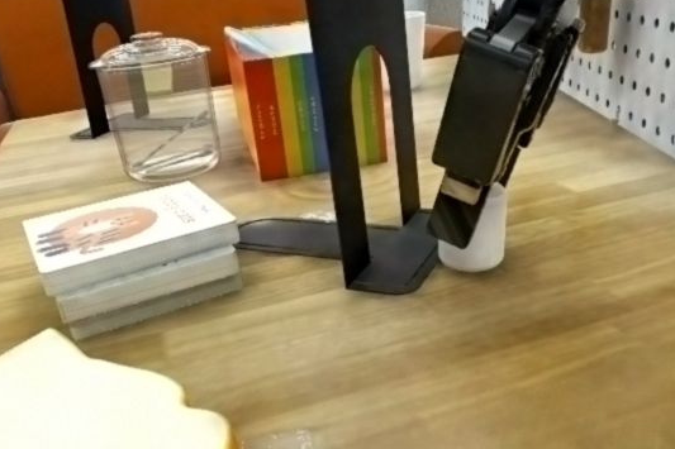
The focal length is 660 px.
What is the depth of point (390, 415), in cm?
25.2
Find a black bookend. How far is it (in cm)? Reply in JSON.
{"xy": [370, 253], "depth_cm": 38.1}
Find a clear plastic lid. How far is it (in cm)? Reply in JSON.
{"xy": [184, 49], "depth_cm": 52.6}
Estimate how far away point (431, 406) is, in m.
0.25
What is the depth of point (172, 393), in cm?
20.9
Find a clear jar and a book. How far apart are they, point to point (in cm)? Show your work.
Clear jar: pixel (177, 100), depth: about 52.7 cm
Book: pixel (210, 264), depth: about 34.0 cm
Gap in the image plane: about 14.8 cm
Depth gap = 52.7 - 34.0 = 18.7 cm
Total distance = sqrt(gap in the image plane^2 + depth gap^2) = sqrt(14.8^2 + 18.7^2) = 23.8 cm
